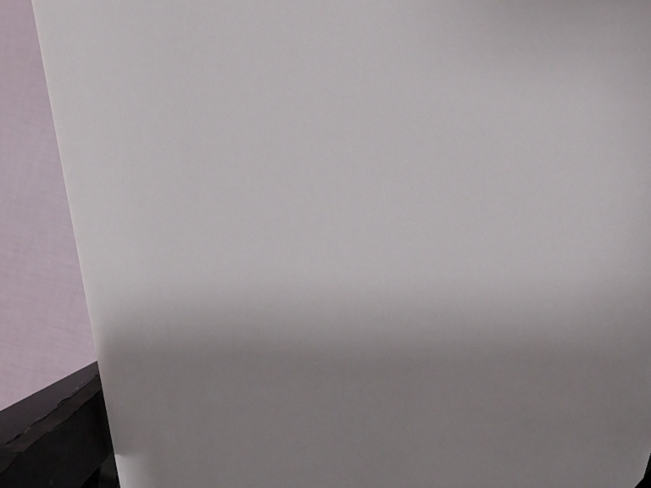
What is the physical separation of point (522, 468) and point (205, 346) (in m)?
0.041

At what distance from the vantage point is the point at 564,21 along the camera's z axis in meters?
0.062

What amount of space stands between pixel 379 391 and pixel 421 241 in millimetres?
19

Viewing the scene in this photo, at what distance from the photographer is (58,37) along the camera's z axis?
63 mm

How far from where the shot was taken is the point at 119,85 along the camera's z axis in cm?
6.3

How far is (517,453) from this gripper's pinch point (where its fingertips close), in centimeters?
2.5

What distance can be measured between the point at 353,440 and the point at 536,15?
49mm

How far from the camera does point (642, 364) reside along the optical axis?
0.263ft

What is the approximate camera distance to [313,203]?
0.069 meters

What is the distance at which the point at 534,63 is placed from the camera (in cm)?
6.3

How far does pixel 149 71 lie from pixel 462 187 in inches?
1.18

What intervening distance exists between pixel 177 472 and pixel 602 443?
4.9 cm

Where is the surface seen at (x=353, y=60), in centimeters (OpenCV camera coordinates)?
(0.2, -1.6, 6.2)

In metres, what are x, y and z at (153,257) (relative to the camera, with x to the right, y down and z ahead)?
(-0.017, 0.001, 0.071)

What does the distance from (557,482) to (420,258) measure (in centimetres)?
3.7

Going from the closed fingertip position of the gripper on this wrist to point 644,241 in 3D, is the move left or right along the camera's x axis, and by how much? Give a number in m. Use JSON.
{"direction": "right", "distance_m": 0.024}

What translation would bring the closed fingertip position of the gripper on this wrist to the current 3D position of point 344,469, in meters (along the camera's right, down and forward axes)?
(-0.006, 0.005, -0.020)

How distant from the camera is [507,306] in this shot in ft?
0.247

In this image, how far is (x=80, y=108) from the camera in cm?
6.5

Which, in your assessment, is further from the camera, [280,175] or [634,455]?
[634,455]

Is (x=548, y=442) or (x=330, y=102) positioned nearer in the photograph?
(x=330, y=102)

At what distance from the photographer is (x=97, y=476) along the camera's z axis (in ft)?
0.309

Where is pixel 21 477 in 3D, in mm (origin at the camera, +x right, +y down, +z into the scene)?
(-27, 21, 65)
